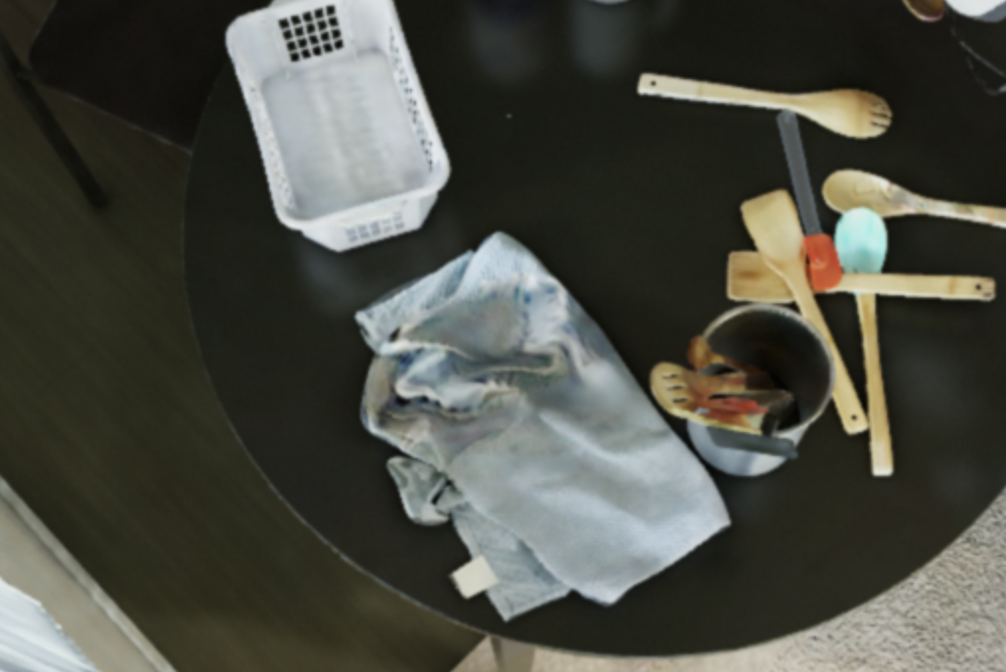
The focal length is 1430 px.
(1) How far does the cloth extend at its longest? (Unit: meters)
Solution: 0.44
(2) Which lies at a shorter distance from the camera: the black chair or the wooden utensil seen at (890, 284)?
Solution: wooden utensil
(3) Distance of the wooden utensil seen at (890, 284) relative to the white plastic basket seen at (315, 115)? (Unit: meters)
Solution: 0.70
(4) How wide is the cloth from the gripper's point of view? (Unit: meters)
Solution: 0.29
